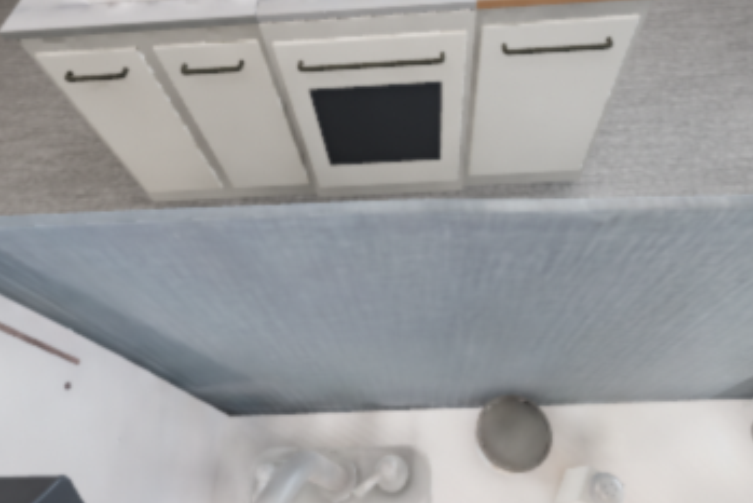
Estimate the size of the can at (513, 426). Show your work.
Real size ≈ 6.4 cm
Edge pixels: (513, 395), (513, 474)
Size in pixels = 474 − 395 = 79 px
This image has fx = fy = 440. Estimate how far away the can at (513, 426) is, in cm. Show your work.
Distance = focal length × real size ÷ size in pixels = 440 × 6.4 ÷ 79 = 35.6 cm
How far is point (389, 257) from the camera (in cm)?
19.9
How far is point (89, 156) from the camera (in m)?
1.35
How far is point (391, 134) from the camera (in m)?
1.02
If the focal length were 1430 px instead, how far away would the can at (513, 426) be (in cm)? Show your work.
Distance = focal length × real size ÷ size in pixels = 1430 × 6.4 ÷ 79 = 115.8 cm
